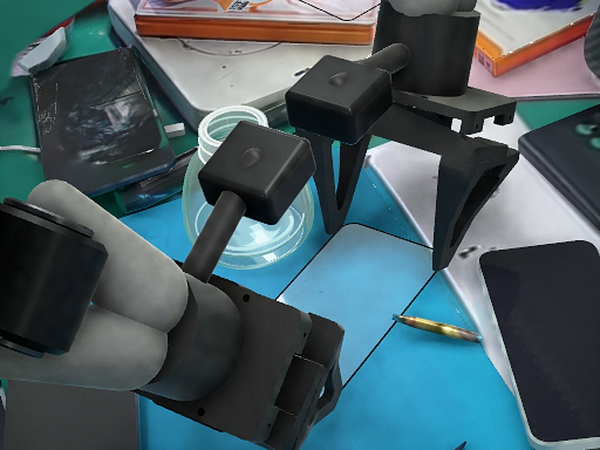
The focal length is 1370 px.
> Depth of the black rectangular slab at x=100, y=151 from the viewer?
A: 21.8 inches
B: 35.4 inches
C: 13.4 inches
B
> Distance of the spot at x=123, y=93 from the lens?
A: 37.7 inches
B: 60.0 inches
A
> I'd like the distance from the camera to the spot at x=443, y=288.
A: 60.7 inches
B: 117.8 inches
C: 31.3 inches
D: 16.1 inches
C
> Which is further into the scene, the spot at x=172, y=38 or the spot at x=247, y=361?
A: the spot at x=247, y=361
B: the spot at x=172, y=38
B
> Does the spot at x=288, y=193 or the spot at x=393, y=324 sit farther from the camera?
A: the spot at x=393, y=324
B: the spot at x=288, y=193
A
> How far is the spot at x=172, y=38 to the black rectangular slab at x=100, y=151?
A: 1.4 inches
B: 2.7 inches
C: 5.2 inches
C
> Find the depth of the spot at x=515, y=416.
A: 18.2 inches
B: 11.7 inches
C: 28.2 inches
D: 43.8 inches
C
